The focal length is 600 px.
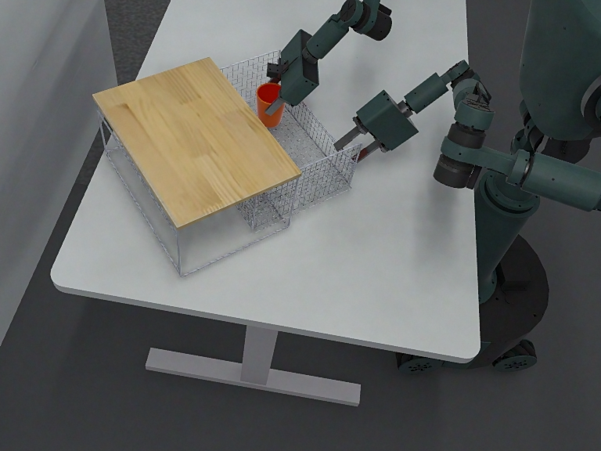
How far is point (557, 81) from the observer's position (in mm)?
1108

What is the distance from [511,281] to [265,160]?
1032 mm

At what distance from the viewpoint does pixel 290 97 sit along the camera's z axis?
49.66 inches

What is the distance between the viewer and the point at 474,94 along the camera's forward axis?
105.9 cm

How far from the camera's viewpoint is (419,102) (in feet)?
4.099

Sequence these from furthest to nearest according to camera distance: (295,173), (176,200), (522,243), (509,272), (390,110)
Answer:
1. (522,243)
2. (509,272)
3. (390,110)
4. (295,173)
5. (176,200)

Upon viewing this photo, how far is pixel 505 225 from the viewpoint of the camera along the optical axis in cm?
153.1

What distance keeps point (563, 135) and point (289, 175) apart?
54.8cm

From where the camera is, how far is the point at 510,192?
4.836ft

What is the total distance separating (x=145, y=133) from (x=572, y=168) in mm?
757

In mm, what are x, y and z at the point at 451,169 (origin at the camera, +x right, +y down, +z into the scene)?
(250, -93, 1000)

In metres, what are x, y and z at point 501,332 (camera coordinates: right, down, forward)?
(0.591, 0.315, 1.775)

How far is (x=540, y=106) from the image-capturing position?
119.8 cm

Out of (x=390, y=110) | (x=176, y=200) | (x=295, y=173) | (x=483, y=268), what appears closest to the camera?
(x=176, y=200)

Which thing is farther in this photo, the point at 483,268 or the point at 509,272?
the point at 509,272

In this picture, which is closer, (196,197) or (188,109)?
(196,197)

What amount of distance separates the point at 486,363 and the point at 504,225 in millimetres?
586

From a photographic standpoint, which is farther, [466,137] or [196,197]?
[196,197]

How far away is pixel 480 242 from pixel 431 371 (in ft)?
1.731

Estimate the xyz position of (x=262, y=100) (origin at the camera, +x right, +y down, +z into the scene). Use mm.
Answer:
(-84, -277, 1336)

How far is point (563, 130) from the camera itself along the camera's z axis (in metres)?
1.173

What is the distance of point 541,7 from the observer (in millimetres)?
1133

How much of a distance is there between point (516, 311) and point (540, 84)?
855 mm
